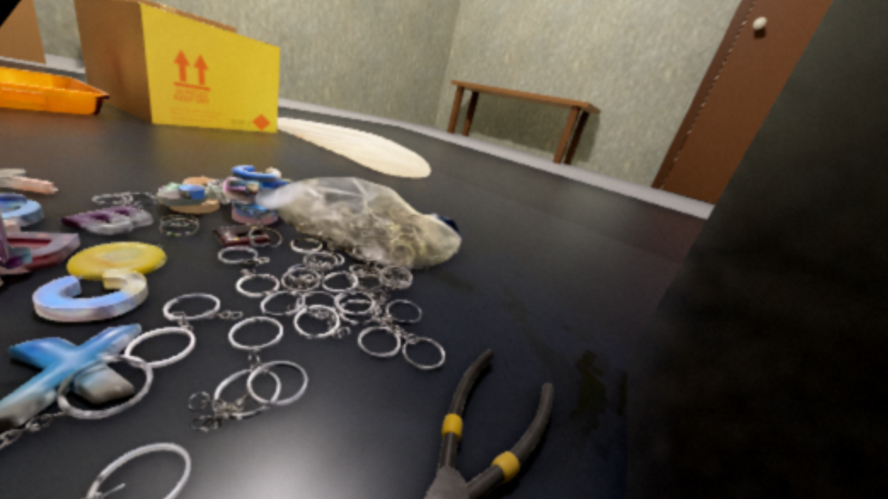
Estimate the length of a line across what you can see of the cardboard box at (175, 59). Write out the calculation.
Actual size ≈ 20.8 cm
Edge pixels: (166, 123), (182, 15)
Size in pixels = √((182 - 166)² + (123 - 15)²) = 109 px
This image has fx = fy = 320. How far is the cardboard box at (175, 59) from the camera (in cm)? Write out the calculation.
Depth = focal length · actual size / size in pixels = 320 · 20.8 / 109 = 61.1 cm
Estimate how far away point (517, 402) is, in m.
0.188
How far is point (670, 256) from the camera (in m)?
0.588
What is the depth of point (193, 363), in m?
0.164
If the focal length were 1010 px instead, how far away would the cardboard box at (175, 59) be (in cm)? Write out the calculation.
Depth = focal length · actual size / size in pixels = 1010 · 20.8 / 109 = 192.7 cm
